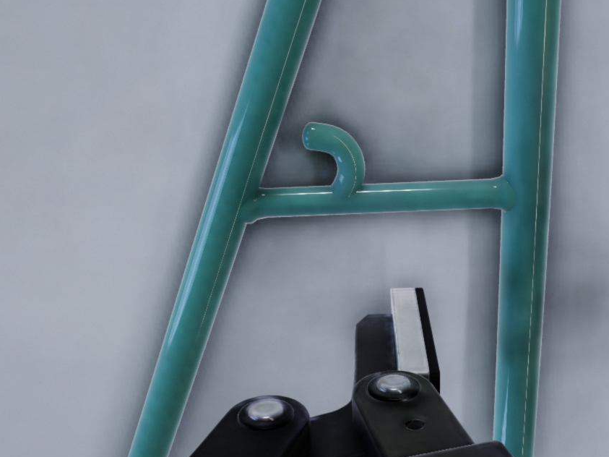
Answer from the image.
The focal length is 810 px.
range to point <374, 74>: 0.148 m
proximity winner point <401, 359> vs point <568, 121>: Point <401, 359>
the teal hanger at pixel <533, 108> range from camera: 0.139 m
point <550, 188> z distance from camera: 0.148 m
